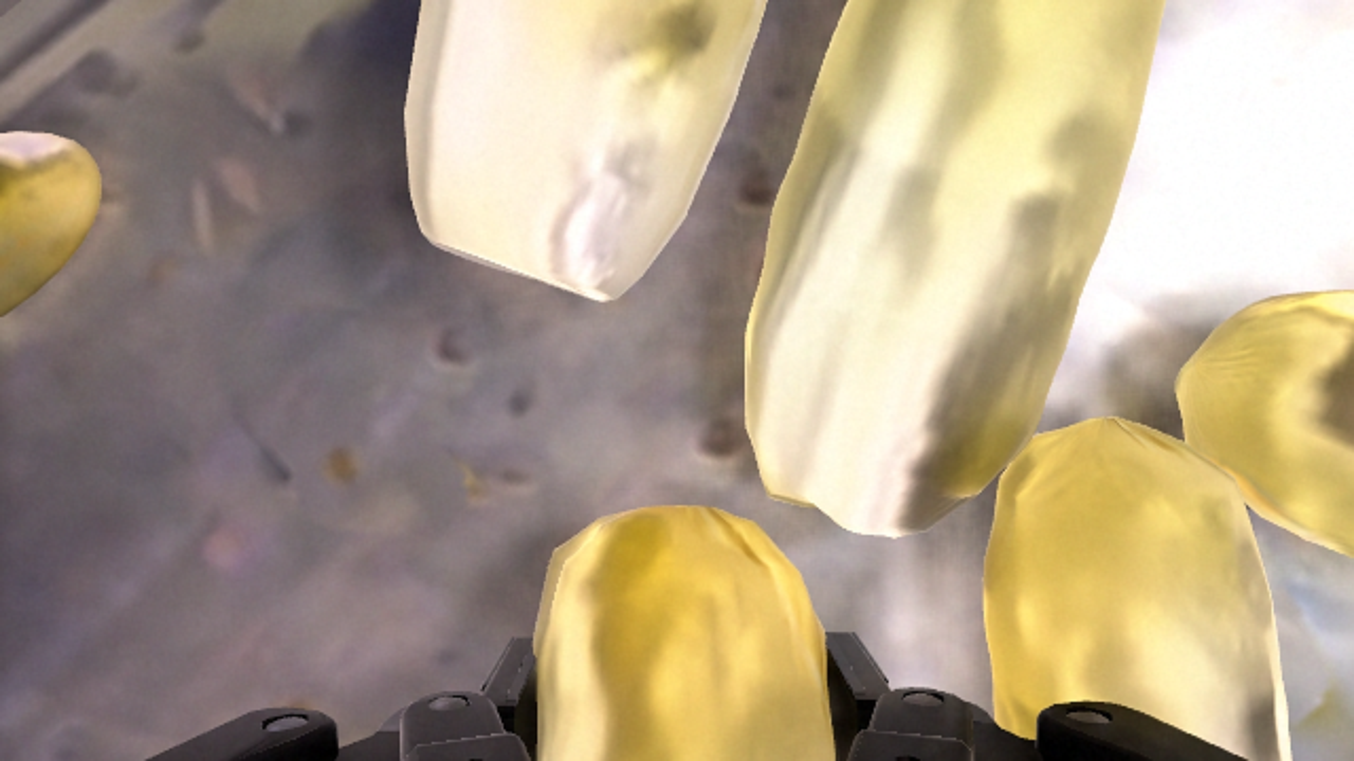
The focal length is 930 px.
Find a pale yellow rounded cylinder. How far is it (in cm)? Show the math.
Pixel: (984, 153)
Endpoints: (781, 188), (1082, 291)
Span in pixels = √((1082 − 781)² + (291 − 188)²) = 318 px
Real span ≈ 4.8 cm
Distance from the camera = focal length × real span ÷ span in pixels = 930 × 4.8 ÷ 318 = 14.0 cm
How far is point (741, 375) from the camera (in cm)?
17.4
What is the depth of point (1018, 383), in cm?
13.4
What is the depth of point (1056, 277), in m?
0.135
